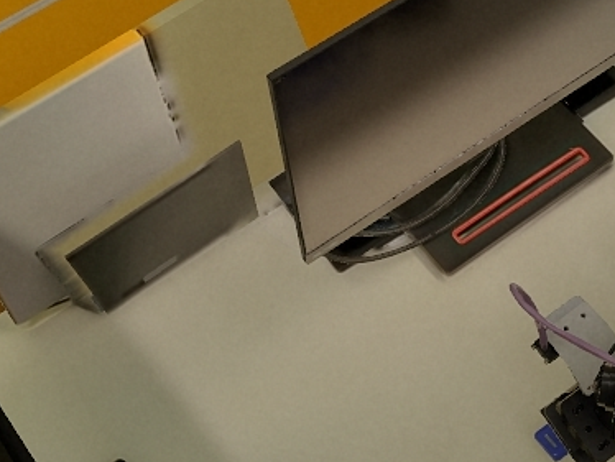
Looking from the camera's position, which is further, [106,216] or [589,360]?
[106,216]

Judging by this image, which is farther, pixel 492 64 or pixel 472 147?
pixel 472 147

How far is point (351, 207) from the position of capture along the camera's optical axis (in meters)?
1.363

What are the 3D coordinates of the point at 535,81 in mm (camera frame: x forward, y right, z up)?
(1401, 220, 144)

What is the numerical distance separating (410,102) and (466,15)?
0.318 feet

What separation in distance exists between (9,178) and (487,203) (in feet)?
1.609

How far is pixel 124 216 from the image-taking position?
1.475m

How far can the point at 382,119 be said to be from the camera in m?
1.281

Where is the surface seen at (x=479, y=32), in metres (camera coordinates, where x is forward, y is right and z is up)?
(1.272, 0.150, 0.174)

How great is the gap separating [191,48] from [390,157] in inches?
8.31

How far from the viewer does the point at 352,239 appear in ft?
5.011

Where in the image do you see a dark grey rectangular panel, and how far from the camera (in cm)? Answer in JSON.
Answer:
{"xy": [193, 232], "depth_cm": 149.7}

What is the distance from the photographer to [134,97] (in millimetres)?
1361

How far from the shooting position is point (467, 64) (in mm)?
1301

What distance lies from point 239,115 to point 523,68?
0.294 m

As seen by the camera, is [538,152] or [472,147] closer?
[472,147]

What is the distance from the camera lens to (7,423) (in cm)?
111.0

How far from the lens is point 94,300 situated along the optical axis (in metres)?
1.519
